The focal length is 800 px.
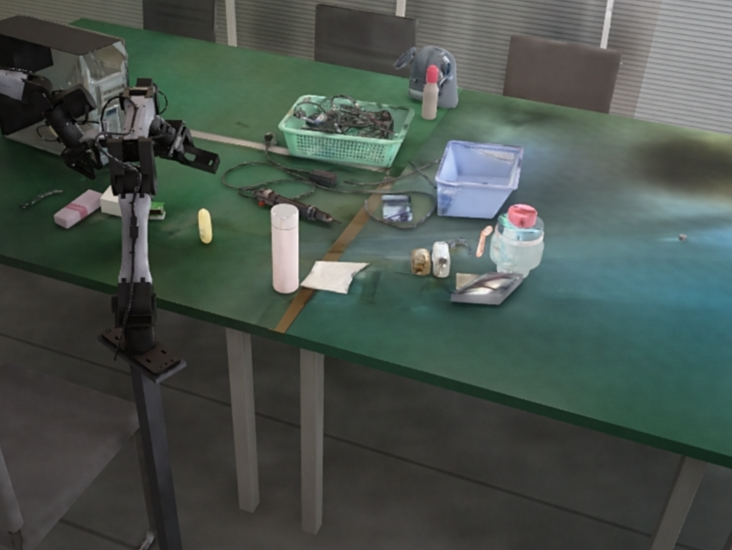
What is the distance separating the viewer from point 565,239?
2205 mm

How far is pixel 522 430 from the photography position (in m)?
2.658

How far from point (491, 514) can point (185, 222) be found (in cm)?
122.1

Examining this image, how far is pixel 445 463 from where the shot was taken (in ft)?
8.284

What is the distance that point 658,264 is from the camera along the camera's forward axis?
6.947 feet

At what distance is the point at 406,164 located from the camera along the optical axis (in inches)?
100.18

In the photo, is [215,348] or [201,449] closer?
[201,449]

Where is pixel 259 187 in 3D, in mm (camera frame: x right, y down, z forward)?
(-314, -258, 2380)

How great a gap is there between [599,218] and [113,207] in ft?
4.480

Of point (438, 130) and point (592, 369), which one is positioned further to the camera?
point (438, 130)

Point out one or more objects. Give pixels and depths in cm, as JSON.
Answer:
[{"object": "white square sheet", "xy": [325, 270], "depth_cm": 202.9}, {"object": "big water bottle", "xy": [518, 248], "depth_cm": 195.7}, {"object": "dark electric screwdriver", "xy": [266, 198], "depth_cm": 227.4}, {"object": "blue plastic basket", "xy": [488, 176], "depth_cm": 248.7}]

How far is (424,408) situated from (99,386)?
43.72 inches

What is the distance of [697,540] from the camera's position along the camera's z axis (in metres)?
2.320

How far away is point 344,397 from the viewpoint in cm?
275.5

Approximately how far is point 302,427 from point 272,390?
0.726 m

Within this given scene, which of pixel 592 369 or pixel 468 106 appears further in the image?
pixel 468 106

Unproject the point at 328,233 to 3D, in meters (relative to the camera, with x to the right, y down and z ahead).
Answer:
(-0.100, -0.112, 2.182)

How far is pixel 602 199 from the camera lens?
7.884 ft
